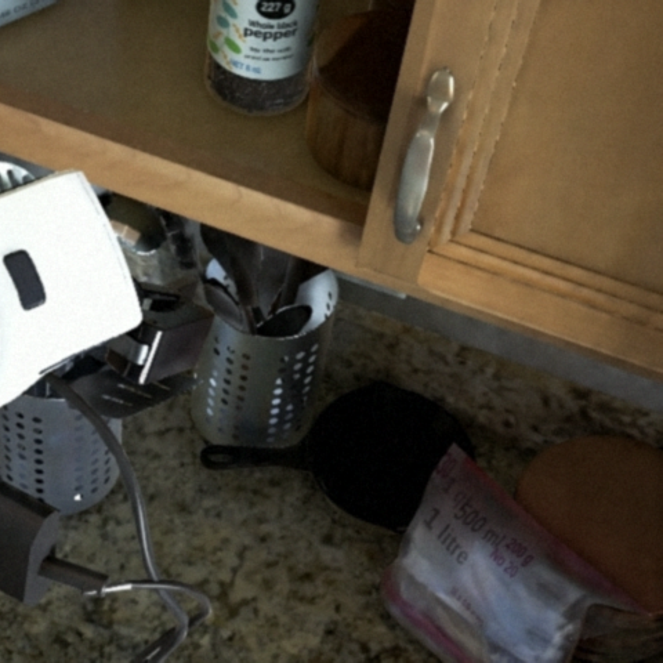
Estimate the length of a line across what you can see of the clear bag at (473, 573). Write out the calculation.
Physical span ≈ 17.2 cm
Endpoints: (412, 520), (570, 658)
Span in pixels = √((570 - 412)² + (658 - 520)²) = 210 px
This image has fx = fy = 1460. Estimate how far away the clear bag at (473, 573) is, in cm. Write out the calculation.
Distance from the camera = focal length · physical span / span in pixels = 1460 · 17.2 / 210 = 119.6 cm
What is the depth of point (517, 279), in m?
0.80
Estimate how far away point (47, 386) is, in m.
1.24
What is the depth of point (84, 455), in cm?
124.6
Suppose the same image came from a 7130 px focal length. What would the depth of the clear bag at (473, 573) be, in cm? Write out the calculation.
Distance from the camera = focal length · physical span / span in pixels = 7130 · 17.2 / 210 = 584.0 cm
